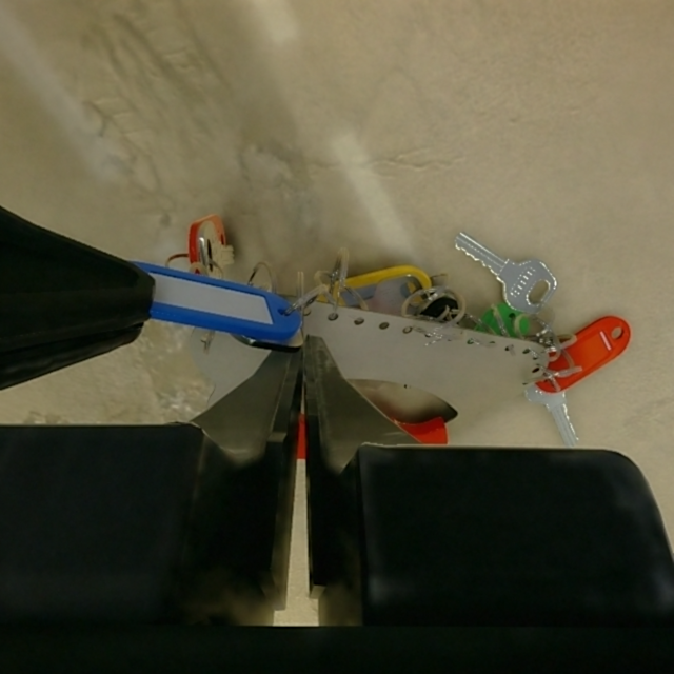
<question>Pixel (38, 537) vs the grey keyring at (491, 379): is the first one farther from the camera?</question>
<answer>No.</answer>
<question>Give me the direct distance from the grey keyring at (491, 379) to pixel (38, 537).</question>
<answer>Somewhere around 20.2 cm.</answer>
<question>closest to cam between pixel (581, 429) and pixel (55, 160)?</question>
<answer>Pixel (55, 160) sits closer.</answer>
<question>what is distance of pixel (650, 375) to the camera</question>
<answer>Estimated at 24.3 cm.</answer>
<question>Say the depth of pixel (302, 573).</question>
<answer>Estimated at 27.6 cm.</answer>
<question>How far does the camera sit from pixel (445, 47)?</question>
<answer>About 19.3 cm from the camera.</answer>
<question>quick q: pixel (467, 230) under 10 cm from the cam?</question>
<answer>No.</answer>
